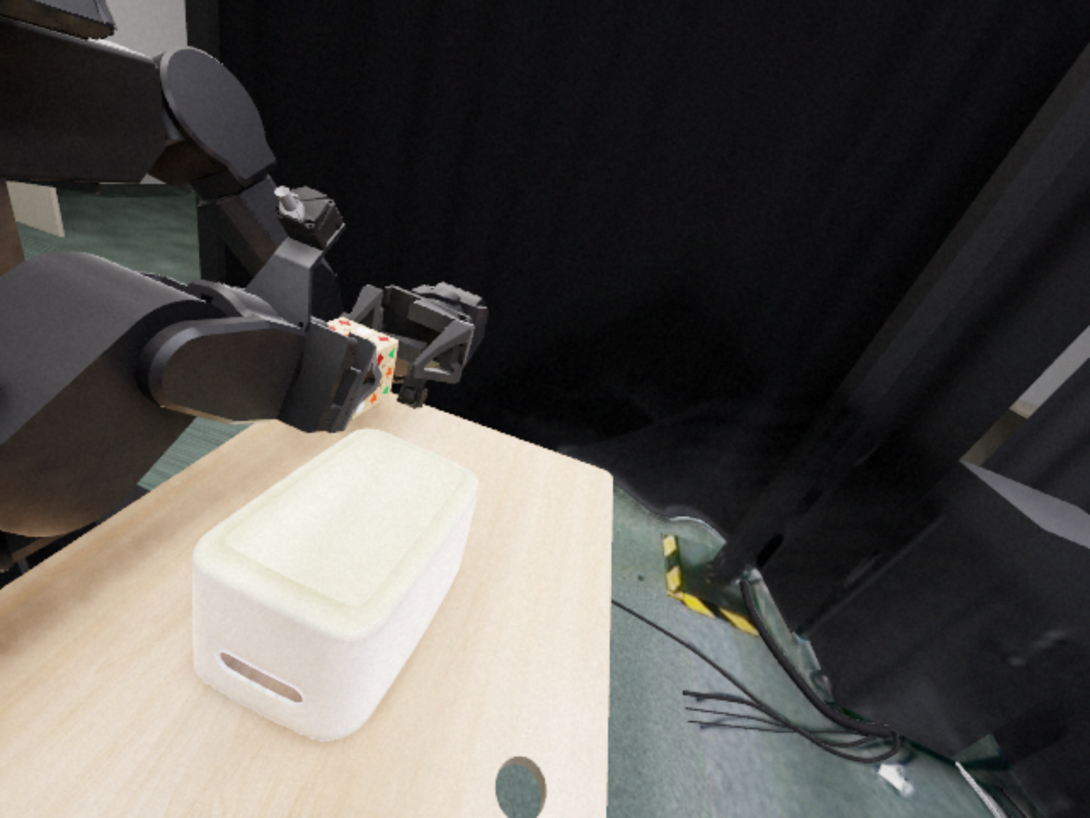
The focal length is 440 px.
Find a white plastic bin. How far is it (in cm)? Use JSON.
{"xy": [392, 535], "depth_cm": 41.2}
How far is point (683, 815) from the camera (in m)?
1.02
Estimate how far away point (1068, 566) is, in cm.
98.7
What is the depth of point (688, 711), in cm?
123.2
